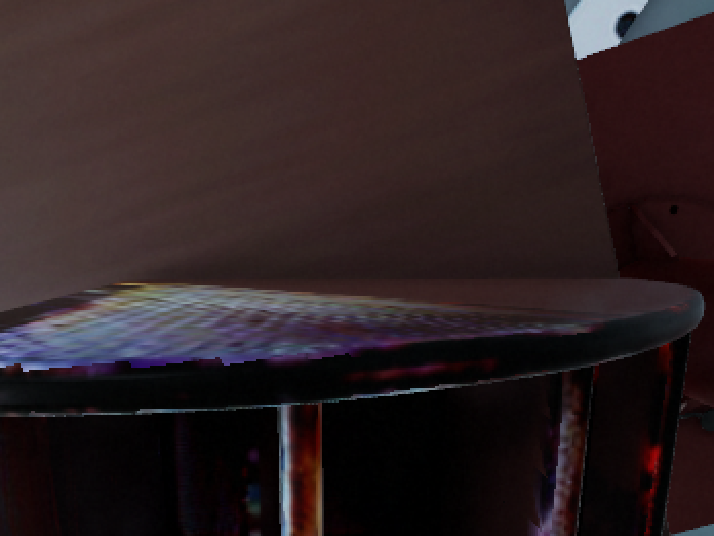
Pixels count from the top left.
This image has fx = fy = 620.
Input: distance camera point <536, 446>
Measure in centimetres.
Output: 11.3
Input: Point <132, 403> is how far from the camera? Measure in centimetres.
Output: 6.4
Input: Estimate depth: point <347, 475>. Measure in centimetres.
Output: 18.7
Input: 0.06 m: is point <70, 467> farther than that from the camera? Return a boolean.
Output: True
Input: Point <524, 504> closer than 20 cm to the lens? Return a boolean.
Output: True
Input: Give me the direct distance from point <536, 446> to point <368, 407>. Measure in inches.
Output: 3.2
